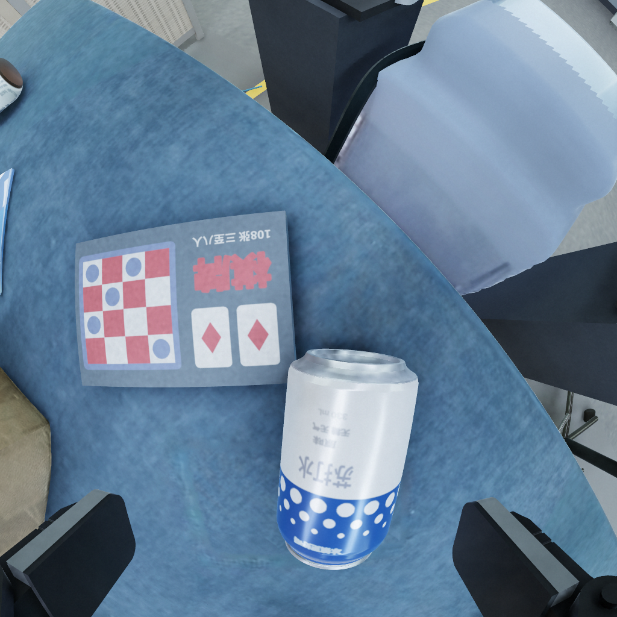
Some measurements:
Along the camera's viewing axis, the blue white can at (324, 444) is 12.5 cm out.
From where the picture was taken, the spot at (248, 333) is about 17.0 cm away.
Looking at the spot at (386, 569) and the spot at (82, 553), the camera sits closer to the spot at (82, 553).
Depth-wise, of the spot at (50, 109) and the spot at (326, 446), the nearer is the spot at (326, 446).
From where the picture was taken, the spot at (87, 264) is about 17.2 cm away.
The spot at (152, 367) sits 17.1 cm from the camera.
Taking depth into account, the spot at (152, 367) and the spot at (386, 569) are 23.0 cm apart.
